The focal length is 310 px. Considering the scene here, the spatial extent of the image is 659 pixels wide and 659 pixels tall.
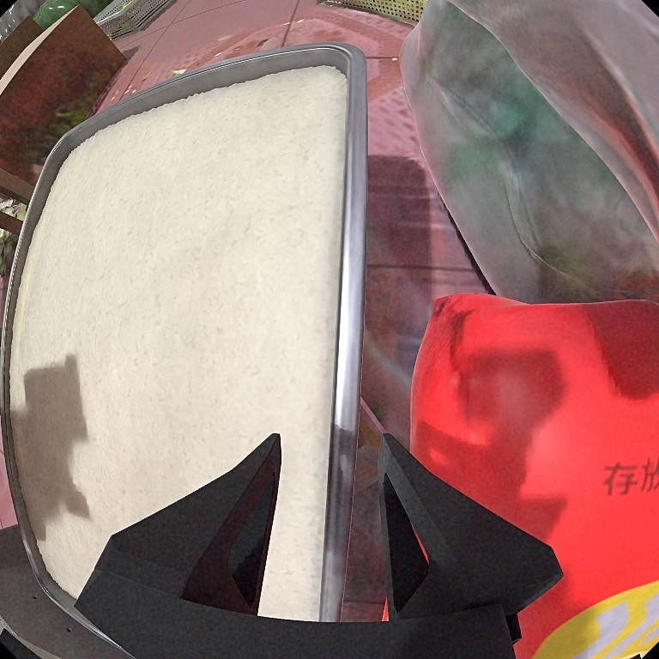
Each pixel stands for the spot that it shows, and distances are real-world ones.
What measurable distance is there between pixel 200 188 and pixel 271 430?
175 mm

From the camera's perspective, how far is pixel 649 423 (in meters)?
0.082

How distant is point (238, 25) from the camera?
0.449 meters

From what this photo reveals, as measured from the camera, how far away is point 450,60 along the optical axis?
179 millimetres

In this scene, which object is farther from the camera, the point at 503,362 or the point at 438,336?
the point at 438,336

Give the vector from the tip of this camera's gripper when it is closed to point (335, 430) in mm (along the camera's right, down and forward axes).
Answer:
(3, 4, 33)

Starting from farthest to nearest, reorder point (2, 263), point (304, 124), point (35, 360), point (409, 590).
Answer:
point (2, 263) → point (35, 360) → point (304, 124) → point (409, 590)

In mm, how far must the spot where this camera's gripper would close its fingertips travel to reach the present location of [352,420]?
34

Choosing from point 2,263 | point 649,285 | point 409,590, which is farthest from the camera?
point 2,263

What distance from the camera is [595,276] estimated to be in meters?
0.139

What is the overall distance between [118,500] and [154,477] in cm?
5.6

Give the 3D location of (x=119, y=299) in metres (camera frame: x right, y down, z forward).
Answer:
(-0.161, -0.023, 0.202)

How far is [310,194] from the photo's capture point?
0.184 m

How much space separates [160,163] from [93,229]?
0.086 metres

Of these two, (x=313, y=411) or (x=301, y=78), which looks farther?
(x=301, y=78)

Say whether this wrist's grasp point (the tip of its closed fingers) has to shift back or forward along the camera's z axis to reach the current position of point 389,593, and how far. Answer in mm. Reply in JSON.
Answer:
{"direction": "back", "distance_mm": 39}

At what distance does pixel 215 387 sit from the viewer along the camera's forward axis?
0.180 metres

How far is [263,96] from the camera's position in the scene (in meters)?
0.201

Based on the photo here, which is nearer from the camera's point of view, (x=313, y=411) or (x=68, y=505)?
(x=313, y=411)

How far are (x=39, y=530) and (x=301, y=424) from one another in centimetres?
37.7

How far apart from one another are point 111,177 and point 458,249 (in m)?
0.372

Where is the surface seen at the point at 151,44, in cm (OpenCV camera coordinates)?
(-49.1, -78.6, 50.1)

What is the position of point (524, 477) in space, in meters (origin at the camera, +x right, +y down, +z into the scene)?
(0.082, 0.062, 0.104)

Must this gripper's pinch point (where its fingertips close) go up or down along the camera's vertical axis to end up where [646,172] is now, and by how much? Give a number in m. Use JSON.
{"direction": "up", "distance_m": 0.079}

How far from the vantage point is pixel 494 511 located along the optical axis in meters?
0.109

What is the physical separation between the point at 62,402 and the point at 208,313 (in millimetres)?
183

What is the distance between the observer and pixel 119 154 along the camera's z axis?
224 mm
